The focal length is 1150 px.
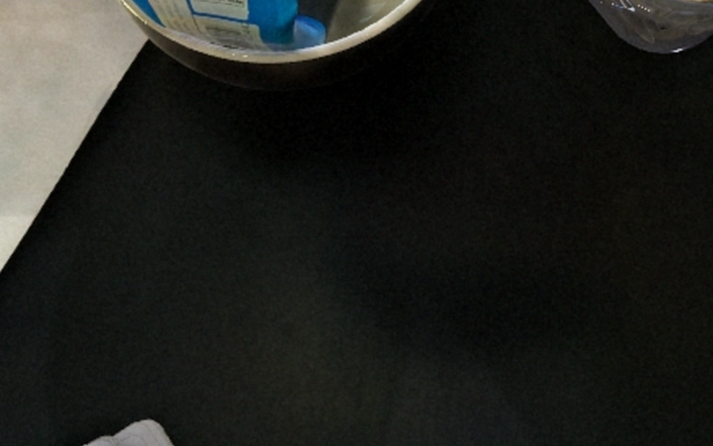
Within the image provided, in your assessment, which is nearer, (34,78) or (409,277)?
(409,277)

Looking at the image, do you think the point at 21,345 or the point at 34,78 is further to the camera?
the point at 34,78

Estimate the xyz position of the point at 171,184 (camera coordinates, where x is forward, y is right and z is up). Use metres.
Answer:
(0.391, -0.062, 0.013)

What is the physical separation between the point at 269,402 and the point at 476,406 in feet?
0.21

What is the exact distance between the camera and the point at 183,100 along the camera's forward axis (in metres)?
0.40

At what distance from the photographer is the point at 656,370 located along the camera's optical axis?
364mm

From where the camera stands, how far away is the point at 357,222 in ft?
1.26

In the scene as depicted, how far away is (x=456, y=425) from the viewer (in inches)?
14.18

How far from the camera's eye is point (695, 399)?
14.18 inches

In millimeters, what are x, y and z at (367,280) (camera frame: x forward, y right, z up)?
(377, 3, -19)

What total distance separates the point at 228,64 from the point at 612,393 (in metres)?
0.16

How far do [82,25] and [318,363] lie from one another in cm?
14.6

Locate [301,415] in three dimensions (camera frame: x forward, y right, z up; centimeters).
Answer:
(36.3, -1.7, -6.0)

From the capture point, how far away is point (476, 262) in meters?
0.38

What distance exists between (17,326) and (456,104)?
163 millimetres

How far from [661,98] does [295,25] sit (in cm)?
14.4

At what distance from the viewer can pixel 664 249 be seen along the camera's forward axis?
0.38m

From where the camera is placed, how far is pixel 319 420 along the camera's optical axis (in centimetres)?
36.2

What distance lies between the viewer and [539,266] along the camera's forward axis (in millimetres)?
377

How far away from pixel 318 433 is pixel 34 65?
0.16 m

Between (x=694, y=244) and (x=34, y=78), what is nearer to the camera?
(x=694, y=244)
